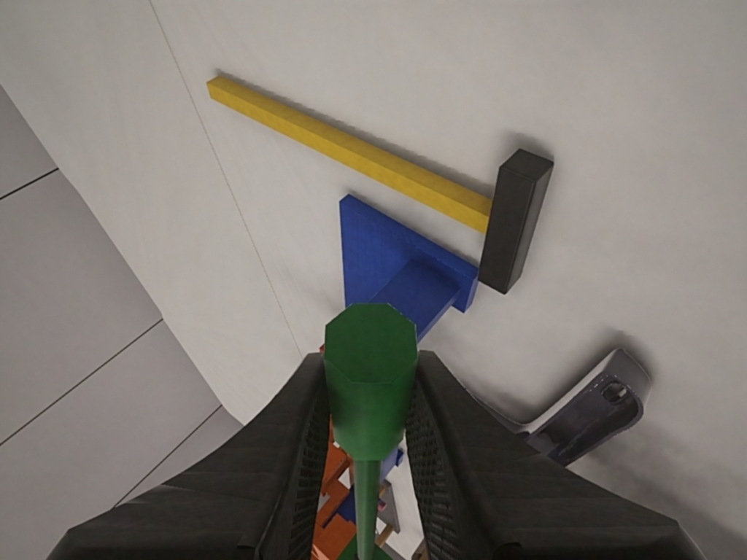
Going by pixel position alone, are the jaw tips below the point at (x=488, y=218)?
Yes.
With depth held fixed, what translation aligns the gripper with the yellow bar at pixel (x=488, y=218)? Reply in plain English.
5.9 centimeters right and 0.8 centimeters up to line up with the yellow bar.
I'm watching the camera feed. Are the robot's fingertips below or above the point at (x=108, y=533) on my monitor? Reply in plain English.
In the picture, the robot's fingertips are above the point at (x=108, y=533).
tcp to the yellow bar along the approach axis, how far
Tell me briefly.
The yellow bar: 12.5 centimeters.
